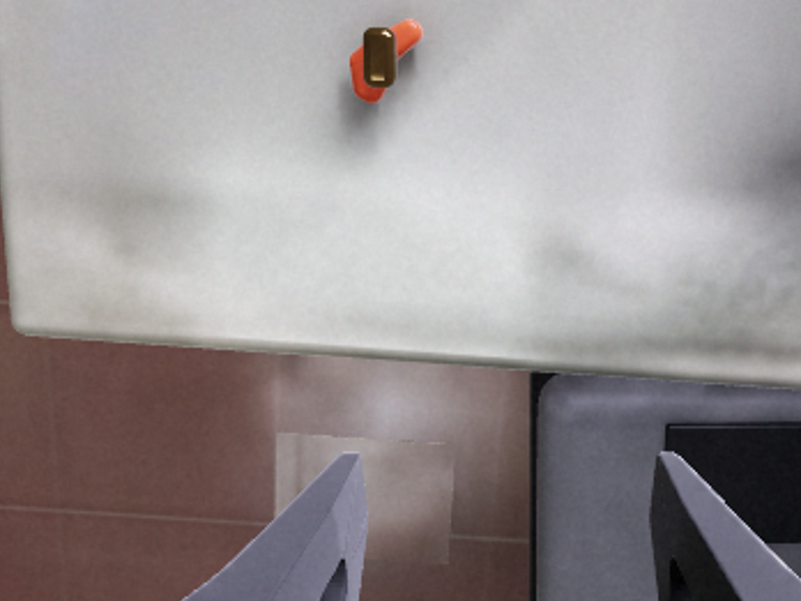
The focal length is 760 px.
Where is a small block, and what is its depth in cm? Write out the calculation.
Pixel: (378, 42)
Edge pixels: (356, 95), (400, 23)
Span in the image = √((400 − 356)² + (95 − 23)²) = 84 px
Physical span ≈ 2.0 cm
Depth = focal length × physical span / span in the image = 760 × 2.0 / 84 = 18.1 cm
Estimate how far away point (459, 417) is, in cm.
103.8
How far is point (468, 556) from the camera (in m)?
1.092
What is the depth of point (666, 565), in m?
0.106
